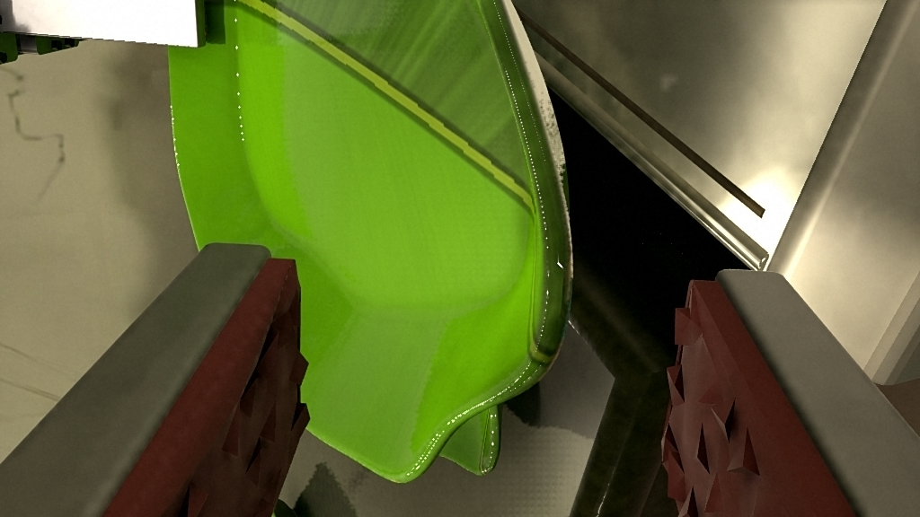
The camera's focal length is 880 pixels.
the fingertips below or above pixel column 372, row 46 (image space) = Below.
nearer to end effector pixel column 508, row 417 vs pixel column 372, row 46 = Pixel column 372, row 46.
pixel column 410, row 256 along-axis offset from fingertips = 4 in.
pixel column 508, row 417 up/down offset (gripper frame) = Down by 5 in.
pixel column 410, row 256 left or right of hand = Left.
